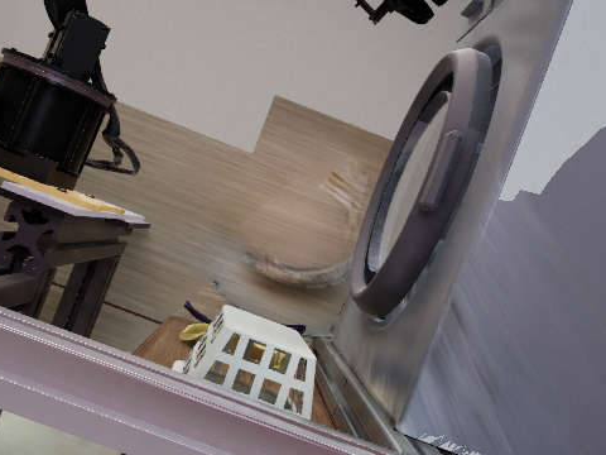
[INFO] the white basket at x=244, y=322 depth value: 46.4 cm
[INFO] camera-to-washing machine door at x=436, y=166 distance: 50.6 cm
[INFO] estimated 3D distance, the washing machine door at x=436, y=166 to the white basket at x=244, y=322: 17.5 cm
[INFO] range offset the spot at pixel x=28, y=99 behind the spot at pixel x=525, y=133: 10.4 cm
